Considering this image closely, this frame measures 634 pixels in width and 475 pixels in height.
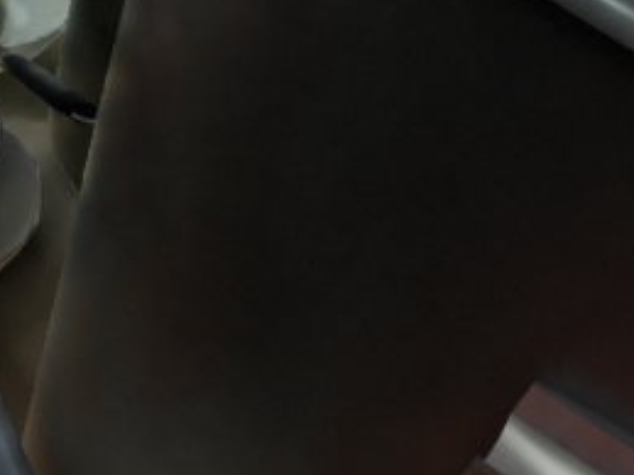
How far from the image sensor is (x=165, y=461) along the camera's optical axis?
25.7 cm

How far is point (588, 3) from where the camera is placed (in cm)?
14.7

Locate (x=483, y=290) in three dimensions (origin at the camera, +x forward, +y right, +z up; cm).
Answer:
(17.7, 2.9, -1.0)

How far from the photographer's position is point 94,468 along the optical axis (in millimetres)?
295

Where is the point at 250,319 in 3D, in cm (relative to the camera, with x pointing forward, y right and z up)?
(21.8, -1.5, -1.9)

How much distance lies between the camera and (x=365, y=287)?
193 mm

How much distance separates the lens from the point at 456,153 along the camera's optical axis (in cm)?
17.2

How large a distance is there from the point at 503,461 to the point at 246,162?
82 mm

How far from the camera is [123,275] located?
0.870 ft

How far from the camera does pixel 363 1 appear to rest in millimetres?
179

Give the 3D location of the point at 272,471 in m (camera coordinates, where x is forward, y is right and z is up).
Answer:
(0.226, -0.010, -0.056)

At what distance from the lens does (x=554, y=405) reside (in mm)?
173

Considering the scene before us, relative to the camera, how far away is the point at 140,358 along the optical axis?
260 millimetres
